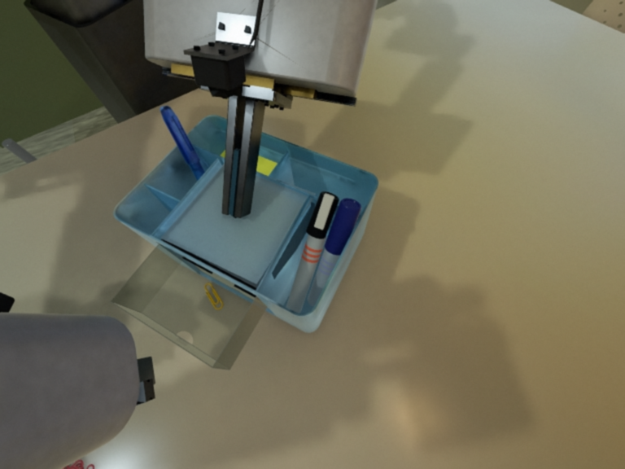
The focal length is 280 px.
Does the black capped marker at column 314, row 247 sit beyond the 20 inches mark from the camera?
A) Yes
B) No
B

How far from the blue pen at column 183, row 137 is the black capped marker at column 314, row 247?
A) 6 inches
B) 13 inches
A

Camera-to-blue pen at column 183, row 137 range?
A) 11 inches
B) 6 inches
A

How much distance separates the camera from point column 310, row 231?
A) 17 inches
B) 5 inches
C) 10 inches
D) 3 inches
C

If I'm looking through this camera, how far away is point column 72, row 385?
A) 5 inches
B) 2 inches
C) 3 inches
C

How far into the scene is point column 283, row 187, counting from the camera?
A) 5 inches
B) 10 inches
B

